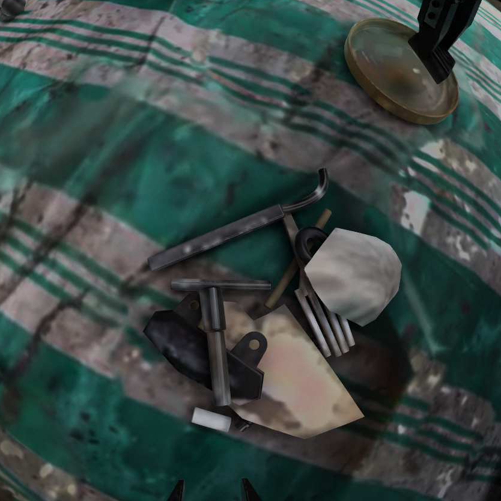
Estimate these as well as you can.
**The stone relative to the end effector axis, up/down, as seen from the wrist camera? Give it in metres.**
0.063 m up

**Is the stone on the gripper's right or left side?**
right

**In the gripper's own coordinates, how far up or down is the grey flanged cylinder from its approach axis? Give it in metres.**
0.324 m up

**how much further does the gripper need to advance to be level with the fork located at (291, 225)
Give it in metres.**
0.090 m

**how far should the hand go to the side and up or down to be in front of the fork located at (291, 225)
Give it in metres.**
0.047 m right; 0.101 m up

